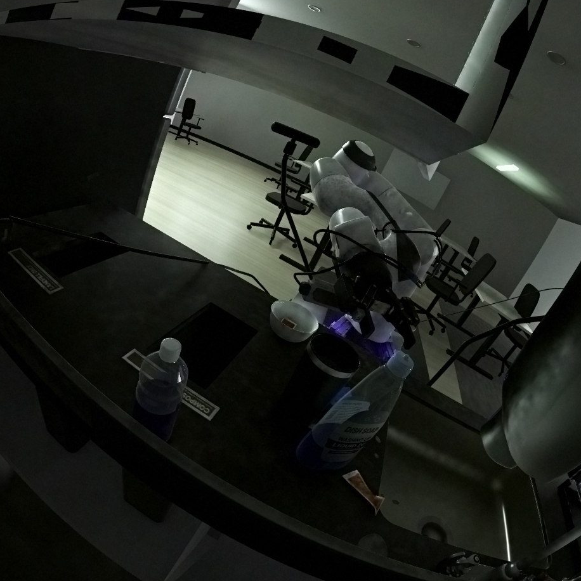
The faucet spout near <541, 553> lies at roughly 28.4 centimetres from the camera.
The distance between the camera and the white bowl near <285, 306> comes out to 80.2 centimetres.
From where the picture was taken, the black cup near <336, 364> is about 53.6 centimetres away.
Relative to the camera, the bottle near <327, 452> sits at a depth of 44.5 centimetres.
Between the bottle near <327, 452> and the surface at <101, 252>, the distance is 87.1 centimetres.
The camera is separated from the surface at <338, 514> by 41.5 centimetres.
